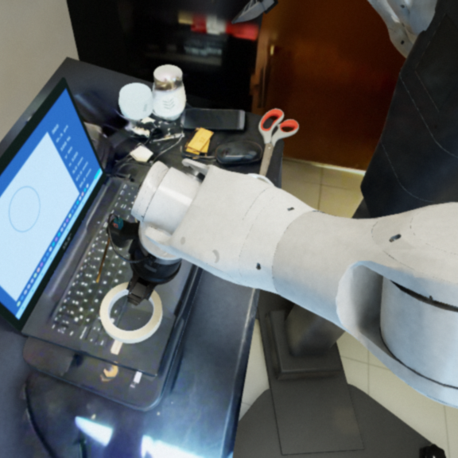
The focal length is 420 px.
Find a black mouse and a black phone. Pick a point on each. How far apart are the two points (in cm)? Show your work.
Black mouse: pixel (242, 151), depth ≈ 94.3 cm
Black phone: pixel (232, 118), depth ≈ 103.6 cm
Gap across the image ≈ 9.8 cm
Depth gap = 103.6 - 94.3 = 9.3 cm
Straight-line distance = sqrt(gap across the image^2 + depth gap^2) = sqrt(9.8^2 + 9.3^2) = 13.5 cm
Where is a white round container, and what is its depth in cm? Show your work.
Location: (140, 101)
Edge pixels: (134, 83), (137, 119)
Size in pixels = sqrt((137 - 134)^2 + (119 - 83)^2) = 36 px
Actual size ≈ 9.0 cm
Depth = focal length * actual size / size in pixels = 420 * 9.0 / 36 = 105.0 cm
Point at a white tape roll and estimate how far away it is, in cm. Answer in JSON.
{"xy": [141, 332], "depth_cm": 68.5}
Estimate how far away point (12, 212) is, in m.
0.641
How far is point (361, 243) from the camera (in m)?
0.290
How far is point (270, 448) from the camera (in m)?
1.285
